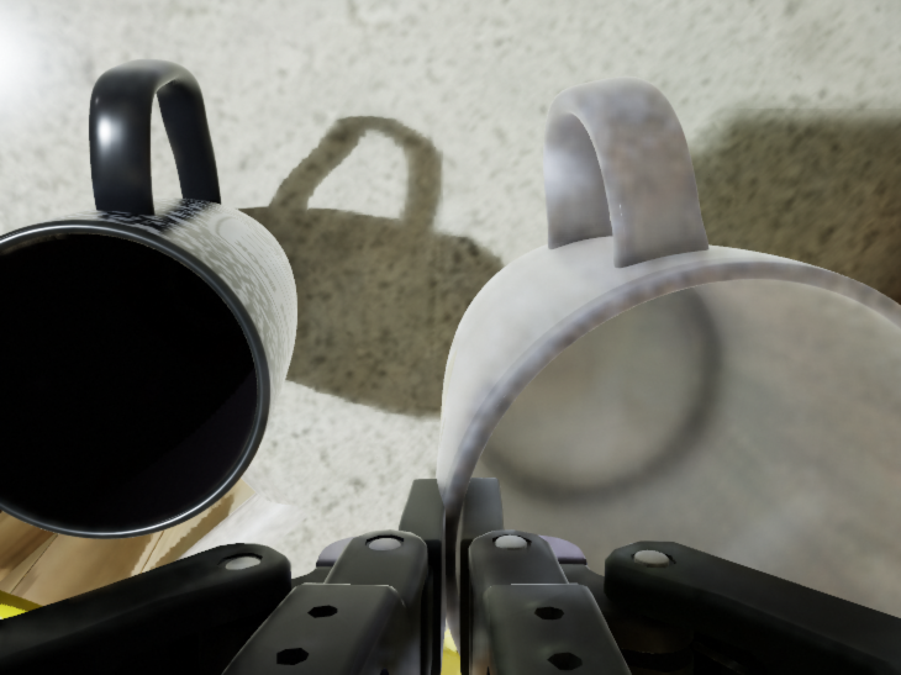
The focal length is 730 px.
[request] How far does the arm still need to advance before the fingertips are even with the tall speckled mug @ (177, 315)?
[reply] 18.6 cm
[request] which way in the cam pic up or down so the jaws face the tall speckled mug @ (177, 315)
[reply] up
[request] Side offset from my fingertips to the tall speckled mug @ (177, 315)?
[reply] left by 13.1 cm
